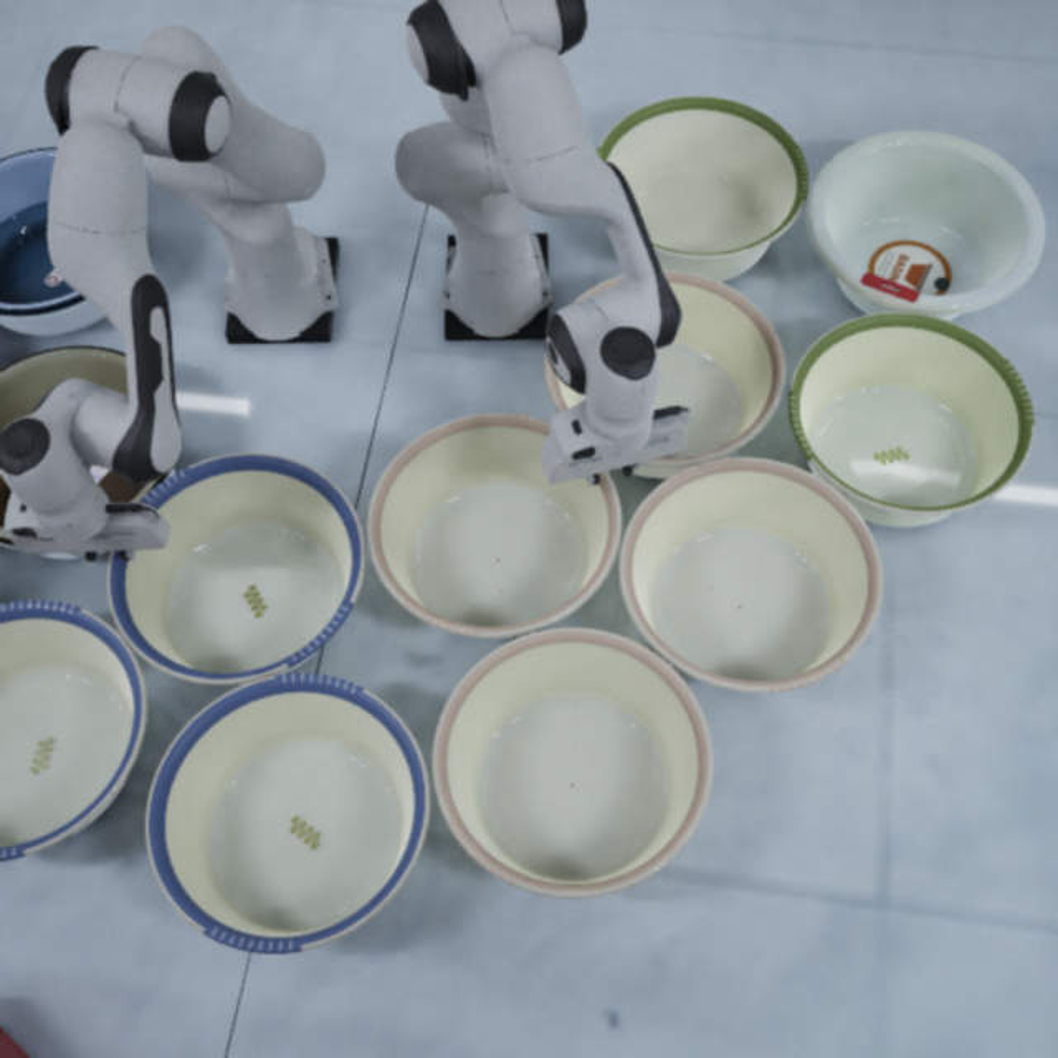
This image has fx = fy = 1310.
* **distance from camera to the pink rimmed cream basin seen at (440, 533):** 2.0 m
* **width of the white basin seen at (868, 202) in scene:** 0.4 m
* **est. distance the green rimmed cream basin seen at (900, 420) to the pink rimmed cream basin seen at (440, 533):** 0.7 m
